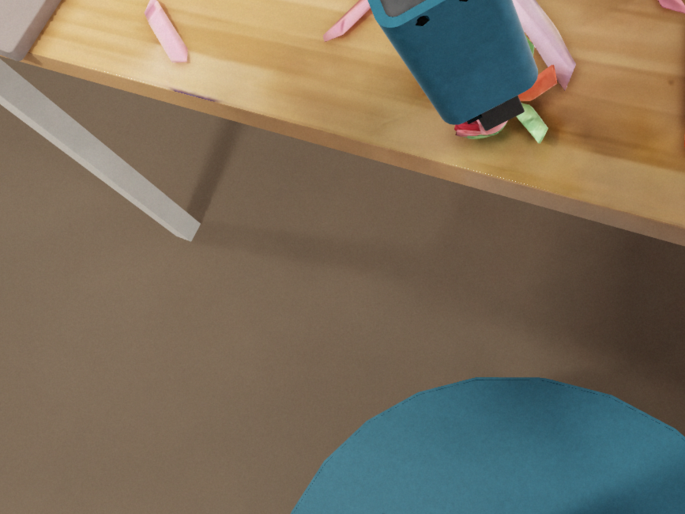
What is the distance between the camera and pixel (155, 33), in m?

0.601 meters

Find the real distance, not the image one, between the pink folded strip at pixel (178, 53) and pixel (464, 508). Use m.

0.561 meters

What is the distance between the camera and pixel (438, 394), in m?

0.883 meters

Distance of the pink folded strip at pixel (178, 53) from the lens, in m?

0.584 meters

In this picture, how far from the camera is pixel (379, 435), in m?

0.888 meters

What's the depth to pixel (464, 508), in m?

0.827 meters

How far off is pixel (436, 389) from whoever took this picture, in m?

0.886 meters

